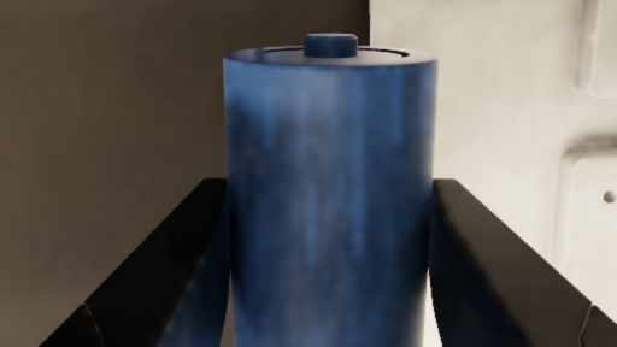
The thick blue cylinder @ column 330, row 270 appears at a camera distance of 9 cm.
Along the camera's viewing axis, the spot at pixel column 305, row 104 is 8 cm out.
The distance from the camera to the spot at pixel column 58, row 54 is 16 cm.
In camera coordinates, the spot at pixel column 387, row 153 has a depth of 9 cm.
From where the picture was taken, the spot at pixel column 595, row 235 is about 16 cm away.
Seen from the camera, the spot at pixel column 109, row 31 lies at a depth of 16 cm.
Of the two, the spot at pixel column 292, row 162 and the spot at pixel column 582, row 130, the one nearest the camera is the spot at pixel column 292, row 162.
